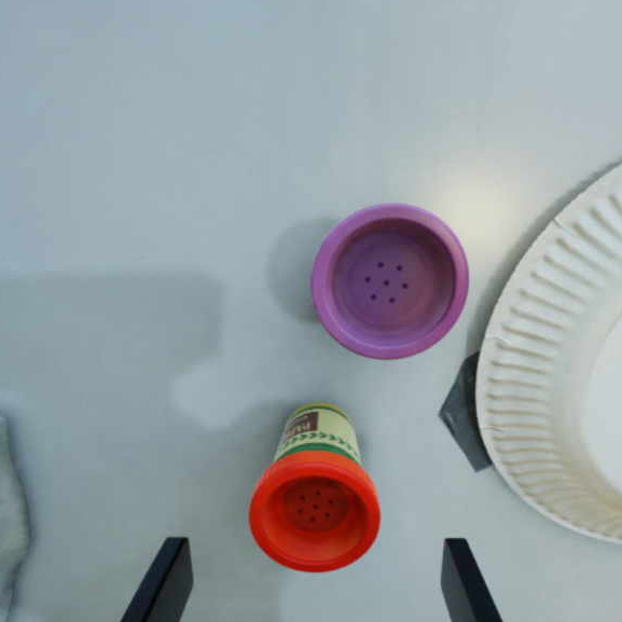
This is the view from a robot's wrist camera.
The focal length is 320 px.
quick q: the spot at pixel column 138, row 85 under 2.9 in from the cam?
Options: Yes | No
No

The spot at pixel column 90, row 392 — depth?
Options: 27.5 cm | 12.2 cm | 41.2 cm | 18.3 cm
18.3 cm

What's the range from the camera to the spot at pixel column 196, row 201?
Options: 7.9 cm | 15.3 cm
15.3 cm

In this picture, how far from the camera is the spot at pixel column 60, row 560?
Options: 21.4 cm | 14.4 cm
21.4 cm

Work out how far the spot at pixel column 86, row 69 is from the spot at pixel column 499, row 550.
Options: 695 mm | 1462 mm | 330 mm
330 mm

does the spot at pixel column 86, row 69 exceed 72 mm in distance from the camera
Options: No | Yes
Yes

